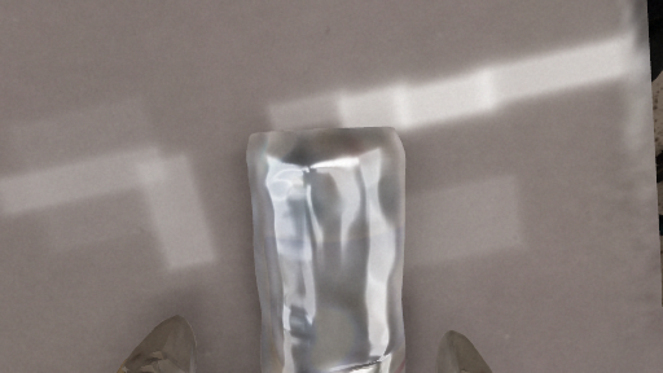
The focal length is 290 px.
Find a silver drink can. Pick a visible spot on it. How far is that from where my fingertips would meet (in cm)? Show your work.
Where the fingertips would meet: at (316, 324), depth ≈ 11.0 cm
Silver drink can: at (330, 246), depth ≈ 7.7 cm
Forward = object depth - fingertip depth = 7.7 - 11.0 = -3.3 cm
Right of the fingertips ≈ 0.5 cm
Down from the fingertips ≈ -3.7 cm
Distance = √(forward² + right² + down²) = √((-3.3)² + 0.5² + (-3.7)²) = 5.0 cm
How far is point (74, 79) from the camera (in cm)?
12.1
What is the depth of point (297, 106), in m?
0.122
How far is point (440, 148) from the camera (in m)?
0.125
